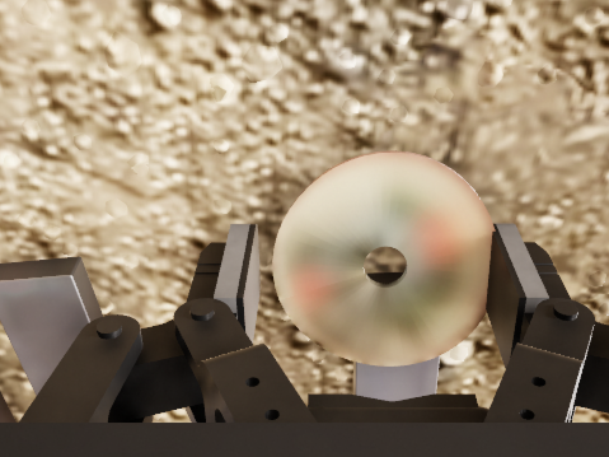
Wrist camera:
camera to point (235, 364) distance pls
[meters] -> 0.134 meters.
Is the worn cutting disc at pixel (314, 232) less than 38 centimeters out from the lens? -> Yes.
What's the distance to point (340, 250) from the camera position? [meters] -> 0.191 meters.
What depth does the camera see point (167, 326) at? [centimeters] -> 16.1 centimeters.
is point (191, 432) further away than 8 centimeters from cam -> No.
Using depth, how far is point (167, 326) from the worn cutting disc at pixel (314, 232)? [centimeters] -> 4.8 centimeters.
